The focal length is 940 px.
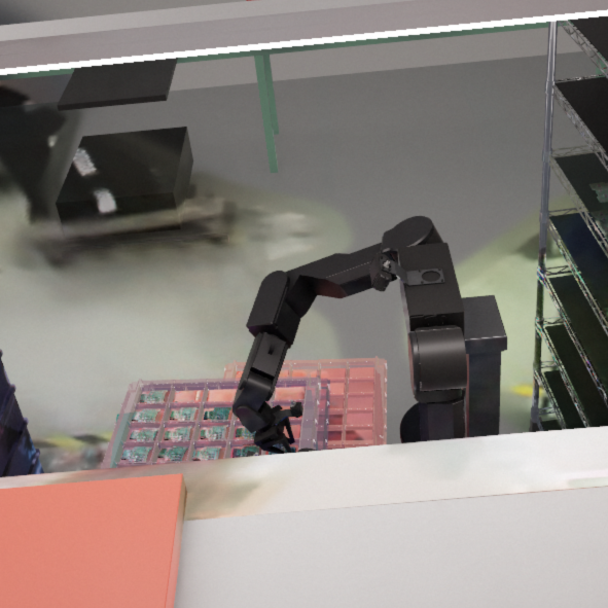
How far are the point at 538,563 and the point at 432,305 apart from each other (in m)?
0.568

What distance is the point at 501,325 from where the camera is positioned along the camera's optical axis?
6.615ft

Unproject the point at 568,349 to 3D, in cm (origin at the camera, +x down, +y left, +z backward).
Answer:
(14.7, -86.1, -303.8)

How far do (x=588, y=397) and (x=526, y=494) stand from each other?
1.257 metres

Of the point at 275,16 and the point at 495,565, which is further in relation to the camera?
the point at 495,565

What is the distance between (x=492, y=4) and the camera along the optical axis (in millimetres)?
1340

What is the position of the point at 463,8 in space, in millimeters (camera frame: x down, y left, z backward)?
(-426, -230, -1344)

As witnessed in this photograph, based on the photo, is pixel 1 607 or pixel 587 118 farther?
pixel 587 118

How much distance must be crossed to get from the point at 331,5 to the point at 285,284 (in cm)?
100.0

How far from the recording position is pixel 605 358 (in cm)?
267.4

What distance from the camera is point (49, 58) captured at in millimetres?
1384

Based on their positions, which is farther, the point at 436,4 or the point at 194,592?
the point at 194,592

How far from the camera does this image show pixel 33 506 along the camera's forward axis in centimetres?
171.4

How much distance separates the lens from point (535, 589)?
1.521 metres

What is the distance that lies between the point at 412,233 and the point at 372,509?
0.709 metres

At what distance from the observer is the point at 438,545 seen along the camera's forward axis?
1612mm

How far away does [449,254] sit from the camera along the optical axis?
6.723 feet

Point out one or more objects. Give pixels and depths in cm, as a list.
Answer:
- salmon-orange slab (86,575): 157.5 cm
